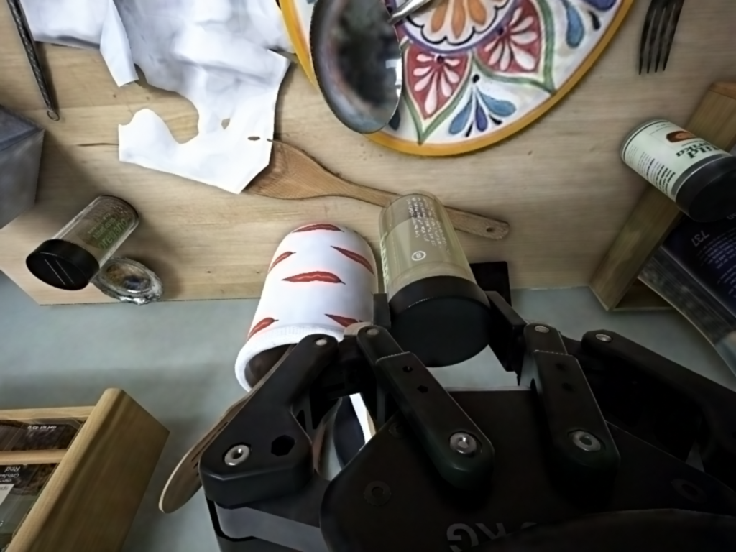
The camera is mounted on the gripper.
### Am I, at my fingertips, closer than 13 centimetres to the wooden spoon at (286,180)? Reply YES or NO.
NO

### what is distance of the small spice jar at (645,146) to the camera
Around 30.9 centimetres

### Measure the gap from the fingertips to the wooden spice shelf at (113,489).
Around 32.4 centimetres

